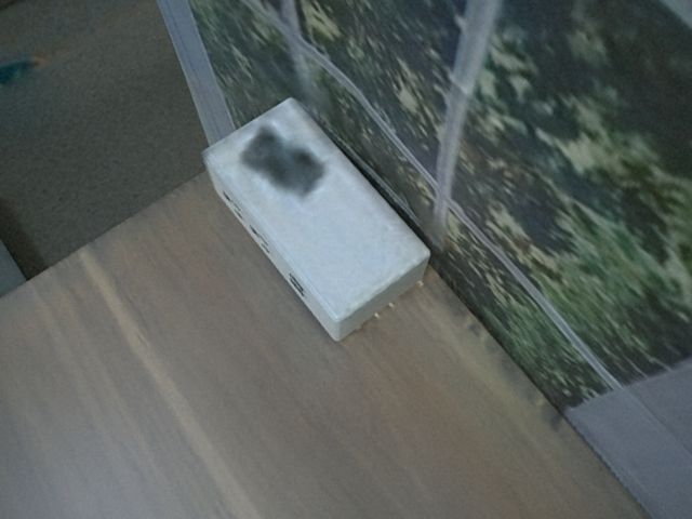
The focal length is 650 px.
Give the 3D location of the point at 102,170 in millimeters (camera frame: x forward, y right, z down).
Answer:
(1437, -541, -198)

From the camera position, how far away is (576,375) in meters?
0.348

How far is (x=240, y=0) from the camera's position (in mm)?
404

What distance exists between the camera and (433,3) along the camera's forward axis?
8.91 inches

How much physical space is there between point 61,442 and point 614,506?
12.81 inches

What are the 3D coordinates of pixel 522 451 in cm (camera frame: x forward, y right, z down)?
(38.3, 10.5, 11.3)

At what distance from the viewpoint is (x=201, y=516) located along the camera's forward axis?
37.0cm

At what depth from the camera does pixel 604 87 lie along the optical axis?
0.183 meters

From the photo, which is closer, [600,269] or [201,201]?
[600,269]

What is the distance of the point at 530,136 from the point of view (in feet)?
0.762

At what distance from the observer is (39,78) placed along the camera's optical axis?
60.14 inches

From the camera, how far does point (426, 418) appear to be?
15.34 inches

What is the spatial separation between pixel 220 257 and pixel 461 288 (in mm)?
163

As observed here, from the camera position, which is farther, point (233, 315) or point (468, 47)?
point (233, 315)

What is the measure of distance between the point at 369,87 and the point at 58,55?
145.1 centimetres

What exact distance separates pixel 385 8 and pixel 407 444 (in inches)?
9.66

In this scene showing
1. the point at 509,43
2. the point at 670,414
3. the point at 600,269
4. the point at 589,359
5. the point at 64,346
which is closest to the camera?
the point at 509,43

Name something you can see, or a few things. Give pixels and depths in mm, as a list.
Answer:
- white box [332,264]: 376 mm
